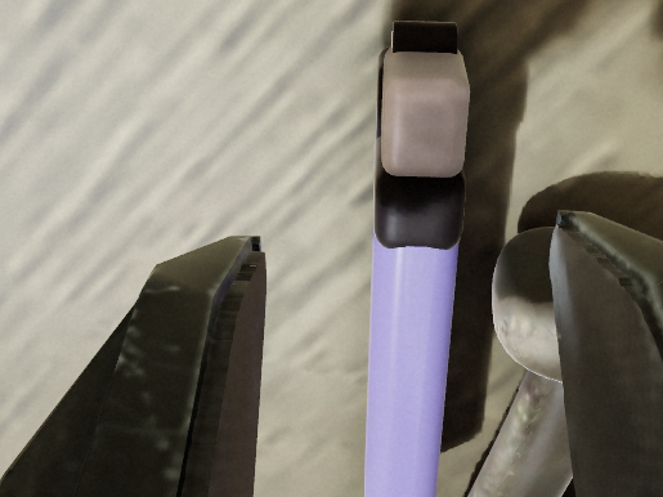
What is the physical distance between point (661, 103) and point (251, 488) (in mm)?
80

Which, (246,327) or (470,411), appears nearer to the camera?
(246,327)

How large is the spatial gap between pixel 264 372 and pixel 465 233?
42 millimetres

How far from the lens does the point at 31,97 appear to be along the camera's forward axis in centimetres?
13.5

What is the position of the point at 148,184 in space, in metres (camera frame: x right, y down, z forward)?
(-0.027, -0.009, 0.141)

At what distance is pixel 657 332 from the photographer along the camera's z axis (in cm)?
6.9

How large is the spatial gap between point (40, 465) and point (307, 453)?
0.10 meters

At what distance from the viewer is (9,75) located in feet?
0.44

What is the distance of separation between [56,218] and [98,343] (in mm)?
24

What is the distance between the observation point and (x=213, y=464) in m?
0.06

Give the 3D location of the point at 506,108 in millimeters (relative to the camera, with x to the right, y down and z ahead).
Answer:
(25, -20, 133)

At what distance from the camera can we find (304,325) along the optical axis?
15.3 cm

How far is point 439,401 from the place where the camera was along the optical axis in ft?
0.44

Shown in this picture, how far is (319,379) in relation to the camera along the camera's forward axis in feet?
0.52

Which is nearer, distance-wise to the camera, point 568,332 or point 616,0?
point 568,332

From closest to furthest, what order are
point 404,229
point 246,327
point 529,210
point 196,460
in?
1. point 196,460
2. point 246,327
3. point 404,229
4. point 529,210

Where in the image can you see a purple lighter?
(401, 348)

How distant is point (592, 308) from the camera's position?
0.09 m
